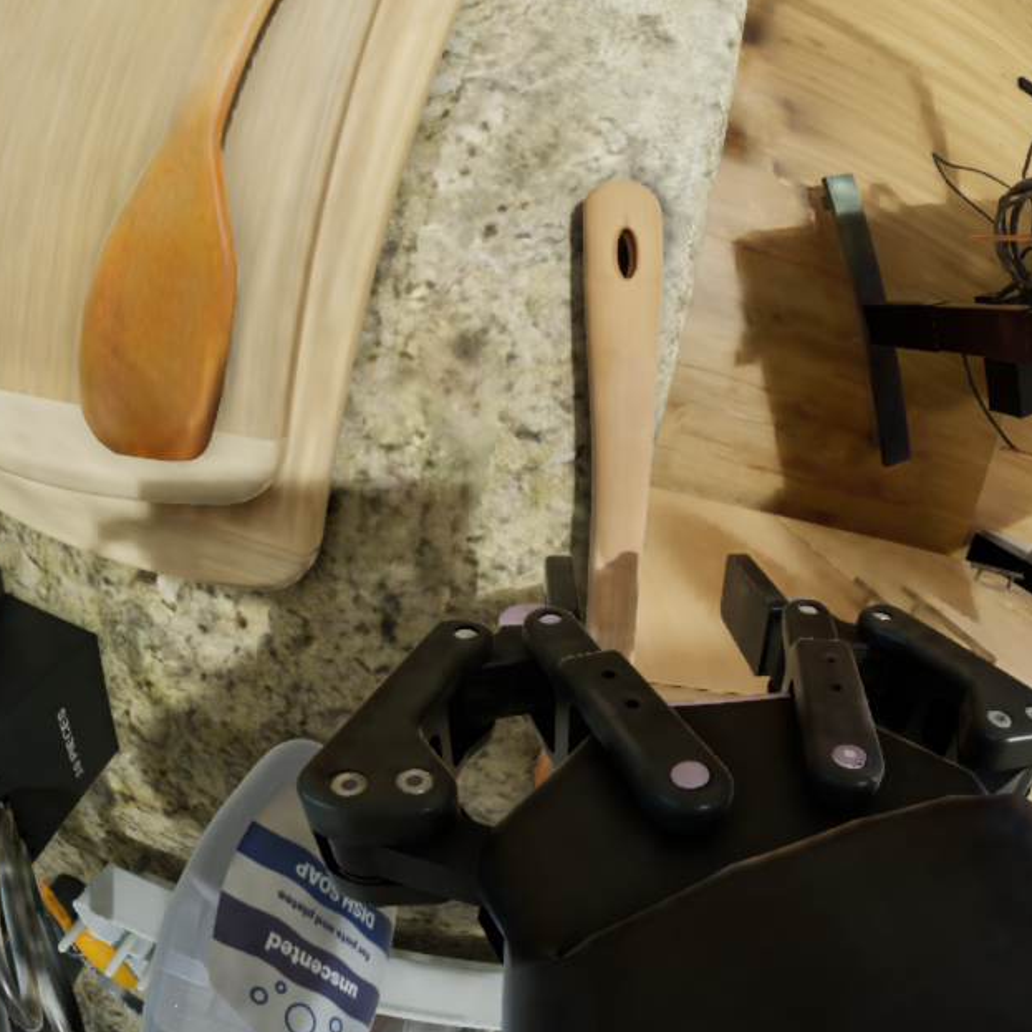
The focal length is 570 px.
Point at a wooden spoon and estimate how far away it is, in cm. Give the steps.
Pixel: (617, 423)
Edge pixels: (591, 421), (653, 421)
Size in pixels = 653 - 591 = 62 px
True size ≈ 2.4 cm
Depth = focal length × true size / size in pixels = 570 × 2.4 / 62 = 22.1 cm
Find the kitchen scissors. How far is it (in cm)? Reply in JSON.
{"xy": [5, 848], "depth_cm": 13.8}
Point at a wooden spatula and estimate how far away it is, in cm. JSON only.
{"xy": [166, 393], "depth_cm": 18.1}
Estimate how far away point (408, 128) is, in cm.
18.2
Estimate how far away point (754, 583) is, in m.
0.143
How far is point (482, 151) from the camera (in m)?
0.198
